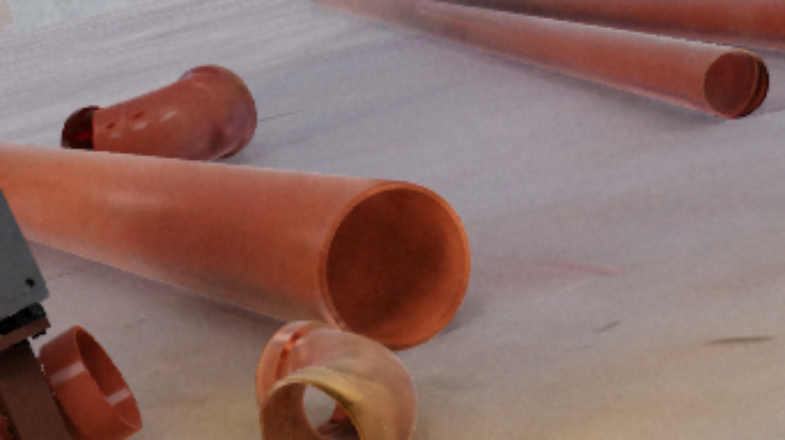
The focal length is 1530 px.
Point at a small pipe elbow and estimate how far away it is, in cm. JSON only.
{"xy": [377, 376], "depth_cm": 76.0}
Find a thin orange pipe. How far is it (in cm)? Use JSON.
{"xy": [673, 79], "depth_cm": 145.2}
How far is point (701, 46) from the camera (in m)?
1.435
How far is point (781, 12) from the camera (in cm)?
161.6
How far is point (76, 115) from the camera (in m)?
1.899
